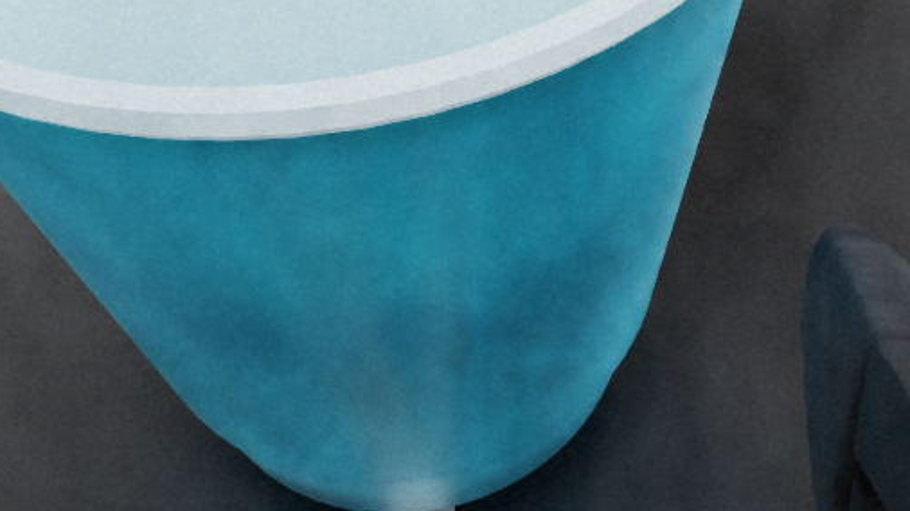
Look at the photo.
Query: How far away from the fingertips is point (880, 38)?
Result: 0.125 m
